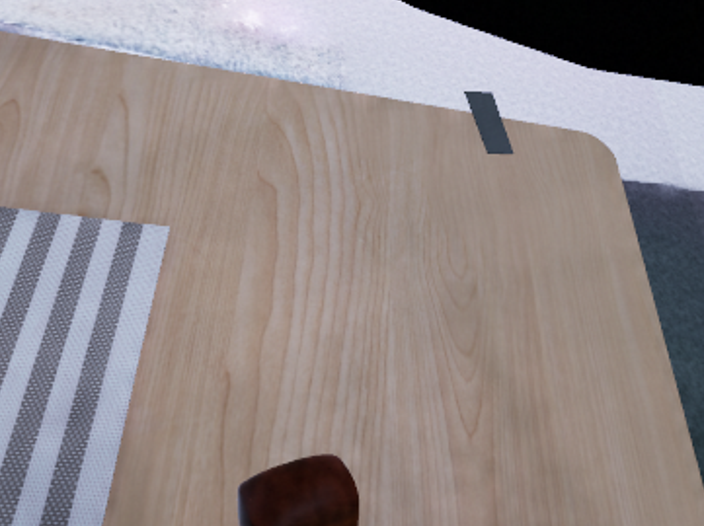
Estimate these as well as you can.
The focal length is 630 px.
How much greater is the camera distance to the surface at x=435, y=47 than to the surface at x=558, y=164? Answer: About 1.041 metres.
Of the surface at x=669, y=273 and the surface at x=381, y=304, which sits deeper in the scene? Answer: The surface at x=669, y=273.
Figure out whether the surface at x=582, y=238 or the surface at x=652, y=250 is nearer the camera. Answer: The surface at x=582, y=238.
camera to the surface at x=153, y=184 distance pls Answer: About 0.371 metres.
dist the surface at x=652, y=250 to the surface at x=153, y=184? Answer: About 1.158 metres.
